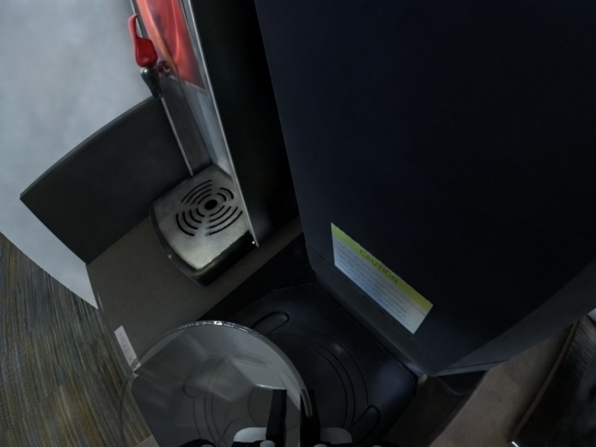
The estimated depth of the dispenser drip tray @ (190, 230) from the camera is thirty-four centimetres.
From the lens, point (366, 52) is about eight centimetres away.
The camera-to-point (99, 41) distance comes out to twenty-three centimetres.
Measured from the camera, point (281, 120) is fifteen centimetres away.
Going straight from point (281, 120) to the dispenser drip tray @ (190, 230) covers twenty-four centimetres.
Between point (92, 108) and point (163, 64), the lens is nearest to point (163, 64).
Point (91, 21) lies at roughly twenty-one centimetres from the camera.
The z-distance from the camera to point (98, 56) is twenty-four centimetres.
